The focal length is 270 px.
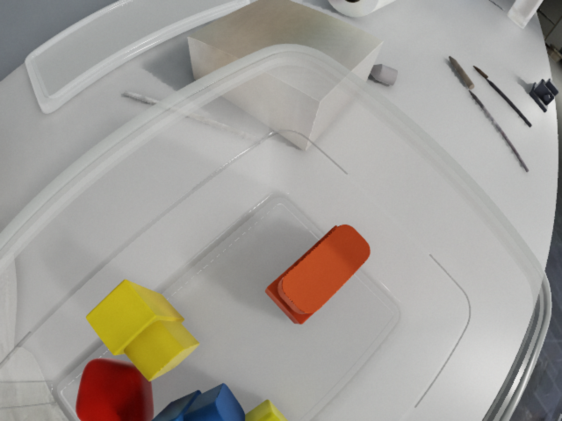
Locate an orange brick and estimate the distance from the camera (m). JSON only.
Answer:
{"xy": [318, 267], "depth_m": 0.149}

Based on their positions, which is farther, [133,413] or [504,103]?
[504,103]

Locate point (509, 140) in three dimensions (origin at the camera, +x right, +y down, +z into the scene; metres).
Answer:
(0.339, -0.103, 0.294)

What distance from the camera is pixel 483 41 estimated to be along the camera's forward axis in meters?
0.463

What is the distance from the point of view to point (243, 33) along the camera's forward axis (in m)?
0.211

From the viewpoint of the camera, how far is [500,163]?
0.908 feet

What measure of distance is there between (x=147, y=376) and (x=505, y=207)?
37.3cm

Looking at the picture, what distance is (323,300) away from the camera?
5.60 inches

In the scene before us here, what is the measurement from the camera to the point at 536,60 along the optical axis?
0.569 m

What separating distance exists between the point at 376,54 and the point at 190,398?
1.072 feet

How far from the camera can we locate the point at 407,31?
14.89 inches

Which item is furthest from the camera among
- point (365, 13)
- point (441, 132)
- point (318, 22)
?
point (365, 13)

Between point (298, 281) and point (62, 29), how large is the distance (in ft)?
1.732

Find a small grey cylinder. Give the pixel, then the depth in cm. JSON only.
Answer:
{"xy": [390, 76], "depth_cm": 27.8}

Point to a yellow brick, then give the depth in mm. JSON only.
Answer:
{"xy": [147, 324], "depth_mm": 109}

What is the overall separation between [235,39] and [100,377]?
27.2 centimetres

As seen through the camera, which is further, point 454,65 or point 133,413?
point 454,65

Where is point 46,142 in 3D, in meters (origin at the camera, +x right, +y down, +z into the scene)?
(-0.251, -0.073, 0.210)

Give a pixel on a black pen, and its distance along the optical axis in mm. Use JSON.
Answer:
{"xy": [493, 86], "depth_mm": 354}

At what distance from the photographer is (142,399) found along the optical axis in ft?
0.375

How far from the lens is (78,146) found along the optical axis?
0.212 meters
